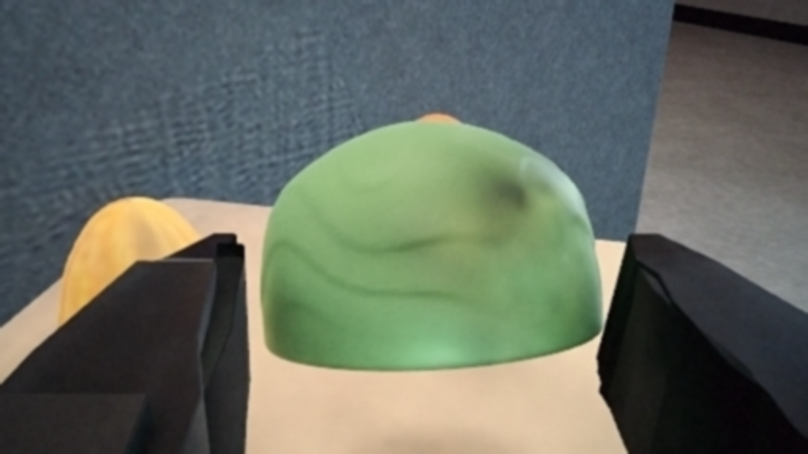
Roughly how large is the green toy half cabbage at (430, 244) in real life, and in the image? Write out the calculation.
Actual size ≈ 4.5 cm
Endpoints: (262, 258), (593, 232)
Size in pixels = √((593 - 262)² + (258 - 232)²) = 332 px
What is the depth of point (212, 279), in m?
0.08
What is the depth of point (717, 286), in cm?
8.7
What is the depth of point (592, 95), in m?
0.43
